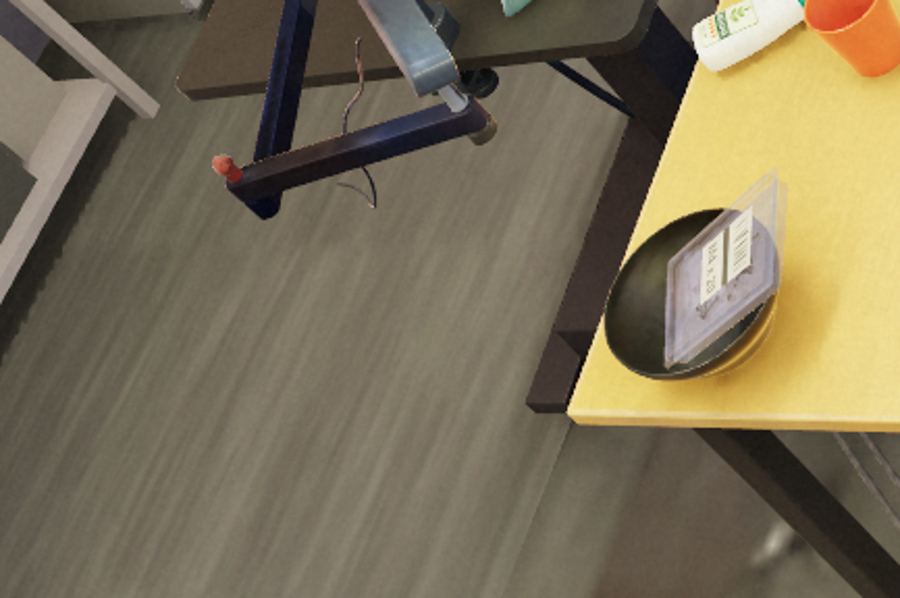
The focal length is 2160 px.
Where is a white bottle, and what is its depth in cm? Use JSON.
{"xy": [759, 17], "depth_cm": 206.1}
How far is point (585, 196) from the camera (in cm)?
325.8
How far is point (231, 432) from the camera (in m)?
3.358
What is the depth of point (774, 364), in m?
1.854
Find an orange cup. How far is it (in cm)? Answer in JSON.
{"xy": [851, 13], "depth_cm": 200.2}
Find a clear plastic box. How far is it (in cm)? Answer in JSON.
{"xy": [740, 268], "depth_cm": 181.2}
